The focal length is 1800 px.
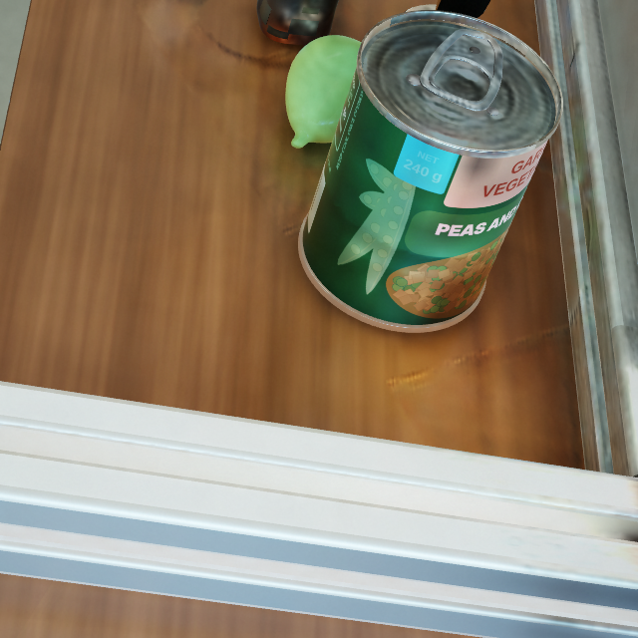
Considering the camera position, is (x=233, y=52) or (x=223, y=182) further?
(x=233, y=52)

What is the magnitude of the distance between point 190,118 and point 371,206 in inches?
4.25

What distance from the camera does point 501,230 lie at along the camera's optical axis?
1.919 ft

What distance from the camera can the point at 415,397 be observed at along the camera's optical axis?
1.918 feet

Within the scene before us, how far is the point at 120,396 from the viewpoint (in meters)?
0.56

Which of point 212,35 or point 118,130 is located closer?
point 118,130

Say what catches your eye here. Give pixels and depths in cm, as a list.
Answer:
- green tin can [450, 220]: 56.5 cm

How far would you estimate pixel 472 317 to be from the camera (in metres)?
0.62

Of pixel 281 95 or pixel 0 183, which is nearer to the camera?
pixel 0 183

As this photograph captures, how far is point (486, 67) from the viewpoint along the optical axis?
1.890 ft

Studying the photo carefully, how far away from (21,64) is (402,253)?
167mm

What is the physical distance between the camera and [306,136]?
0.64 m

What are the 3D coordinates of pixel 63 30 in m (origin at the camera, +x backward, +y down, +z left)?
(-0.666, -0.107, 0.095)

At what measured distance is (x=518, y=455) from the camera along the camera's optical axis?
0.58 m

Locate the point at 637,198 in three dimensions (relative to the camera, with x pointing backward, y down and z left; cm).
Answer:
(-60.0, -4.0, -10.6)

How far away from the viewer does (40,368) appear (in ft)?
1.82

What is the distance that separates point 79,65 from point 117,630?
23.9 cm

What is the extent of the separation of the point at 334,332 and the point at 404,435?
0.149 ft
